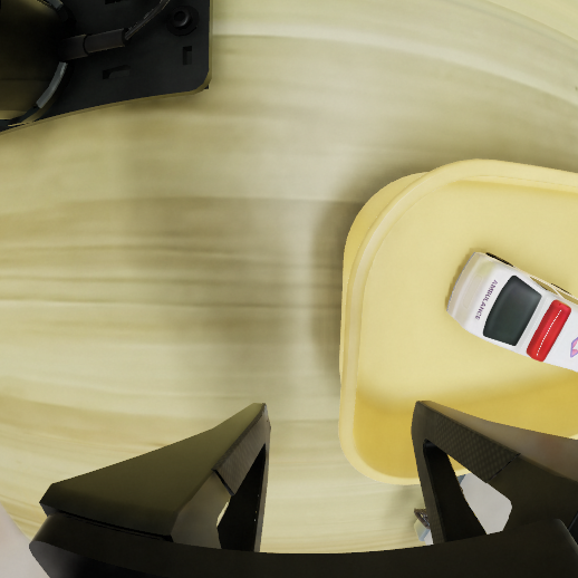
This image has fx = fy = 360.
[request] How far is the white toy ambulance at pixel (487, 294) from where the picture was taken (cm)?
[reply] 16.6 centimetres
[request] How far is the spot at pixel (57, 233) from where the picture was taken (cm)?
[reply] 17.1 centimetres
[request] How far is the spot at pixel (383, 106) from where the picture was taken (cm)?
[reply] 15.6 centimetres
